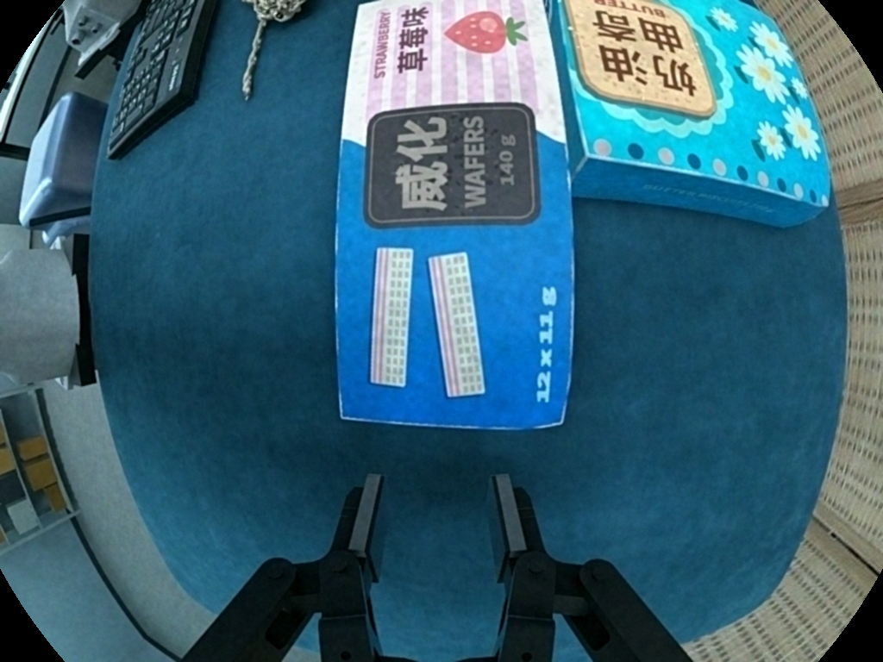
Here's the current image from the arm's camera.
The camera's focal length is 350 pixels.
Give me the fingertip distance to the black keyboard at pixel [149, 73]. approx 41.7 cm
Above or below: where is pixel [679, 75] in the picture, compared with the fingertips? In the picture, pixel [679, 75] is above the fingertips.
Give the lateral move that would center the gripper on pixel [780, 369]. Just about 22.5 cm to the right.
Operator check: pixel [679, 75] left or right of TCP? Right, I think.
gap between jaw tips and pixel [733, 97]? That's about 22.9 cm.
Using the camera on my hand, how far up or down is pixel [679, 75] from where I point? Nudge it 17.7 cm up.
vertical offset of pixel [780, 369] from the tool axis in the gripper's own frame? I'd say 2.7 cm up.
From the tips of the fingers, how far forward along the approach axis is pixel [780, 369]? It's 4.0 cm.
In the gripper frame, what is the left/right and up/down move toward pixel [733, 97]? You'd move 14.2 cm to the right and 17.4 cm up.
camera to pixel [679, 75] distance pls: That's 10.1 cm.
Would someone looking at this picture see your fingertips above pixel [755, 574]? Yes.
